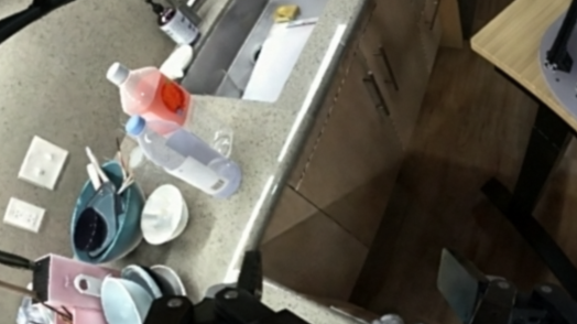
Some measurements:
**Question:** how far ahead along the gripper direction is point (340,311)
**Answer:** 350 mm

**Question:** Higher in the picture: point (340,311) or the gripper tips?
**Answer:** the gripper tips

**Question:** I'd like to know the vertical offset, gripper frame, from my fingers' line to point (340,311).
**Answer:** down by 268 mm

